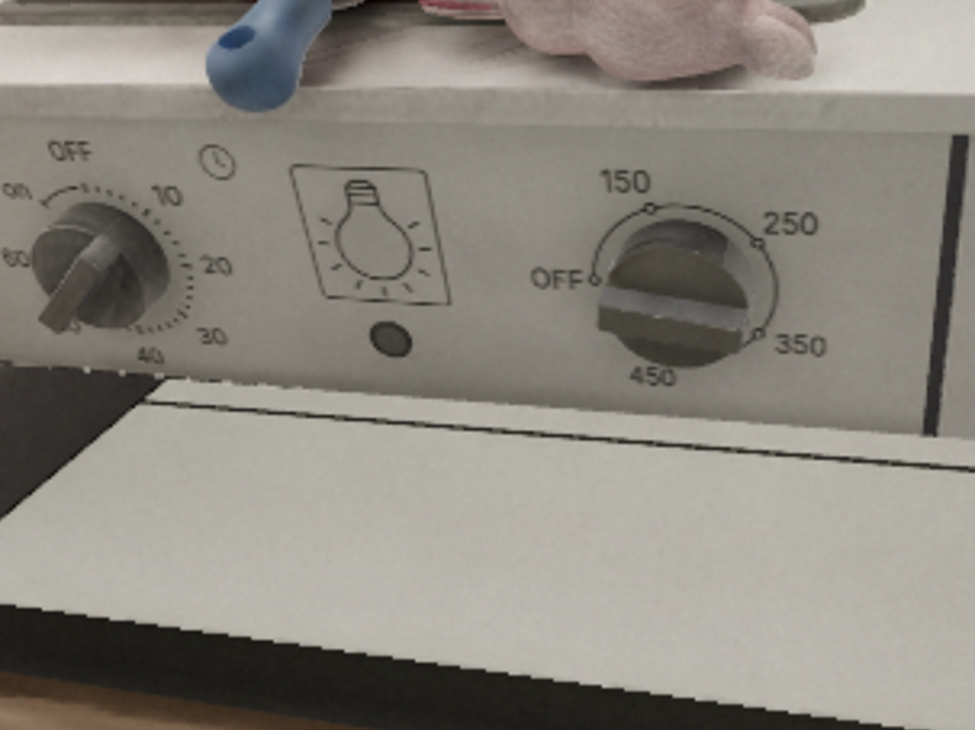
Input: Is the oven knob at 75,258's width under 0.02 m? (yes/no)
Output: No
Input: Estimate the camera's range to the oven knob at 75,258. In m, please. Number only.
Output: 0.332
